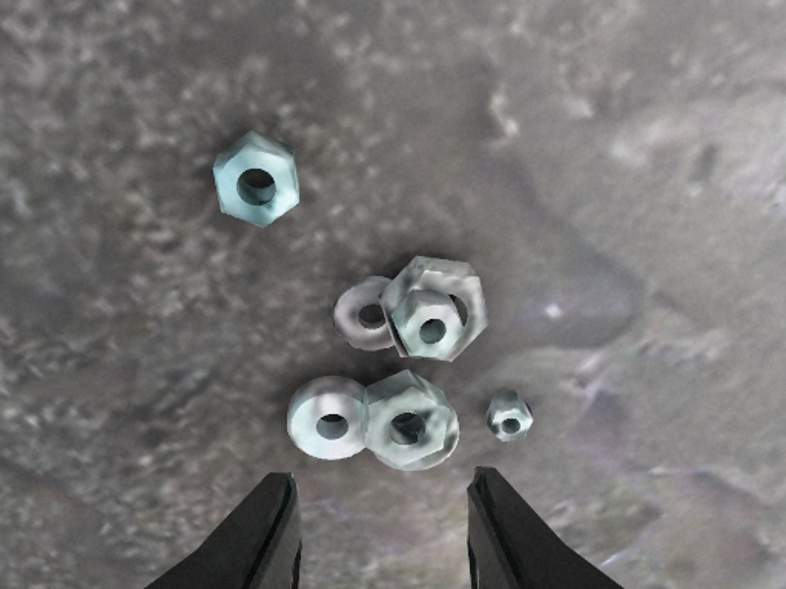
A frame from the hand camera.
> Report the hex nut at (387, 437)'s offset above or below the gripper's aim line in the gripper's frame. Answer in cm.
Down 1.7 cm
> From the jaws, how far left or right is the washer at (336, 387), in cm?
Left 1.2 cm
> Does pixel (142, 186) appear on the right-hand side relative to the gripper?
No
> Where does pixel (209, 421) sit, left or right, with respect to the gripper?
Left
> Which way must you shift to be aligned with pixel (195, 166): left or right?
Left
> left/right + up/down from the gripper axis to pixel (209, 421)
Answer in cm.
Left 4.5 cm, down 2.2 cm
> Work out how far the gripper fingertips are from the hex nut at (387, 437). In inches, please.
Roughly 1.9 in
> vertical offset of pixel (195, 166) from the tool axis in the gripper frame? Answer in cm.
Up 4.5 cm
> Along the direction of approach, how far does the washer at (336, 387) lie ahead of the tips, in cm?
Roughly 5.3 cm
